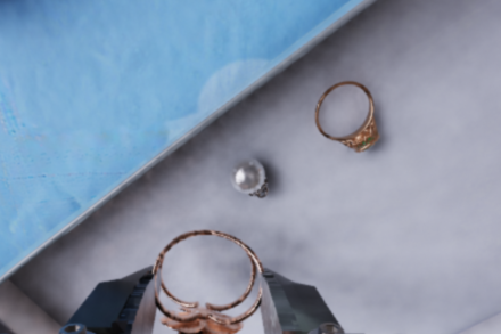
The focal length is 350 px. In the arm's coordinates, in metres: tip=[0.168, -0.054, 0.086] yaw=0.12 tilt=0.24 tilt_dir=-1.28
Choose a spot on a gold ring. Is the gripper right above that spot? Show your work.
Gold ring: at (366, 136)
Where the gripper would land: (208, 245)
Gap right in the image ≈ 0.060 m
Gap up in the image ≈ 0.049 m
Image right, in the arm's axes = (cos(yaw), sin(yaw)) = (cos(0.12), sin(0.12)) = (0.993, 0.120)
Image up, in the arm's axes = (-sin(yaw), cos(yaw)) = (-0.120, 0.993)
Move = gap right * image right + gap up * image up = 0.060 * (0.993, 0.120) + 0.049 * (-0.120, 0.993) = (0.054, 0.056) m
Goal = tip + move = (0.168, -0.054) + (0.054, 0.056) = (0.222, 0.002) m
Distance to move = sqrt(0.054^2 + 0.056^2) = 0.078 m
Lined up (within 0.02 m)? 0.078 >= 0.02, so no
